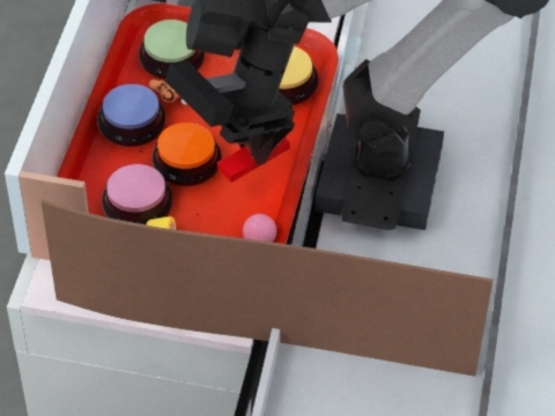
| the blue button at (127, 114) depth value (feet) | 7 |
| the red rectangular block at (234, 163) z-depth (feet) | 7 |
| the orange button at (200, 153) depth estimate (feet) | 7 |
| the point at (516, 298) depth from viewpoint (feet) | 7 |
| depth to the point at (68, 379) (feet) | 7 |
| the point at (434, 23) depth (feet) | 6 |
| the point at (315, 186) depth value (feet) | 7 |
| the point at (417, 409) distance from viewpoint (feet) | 6 |
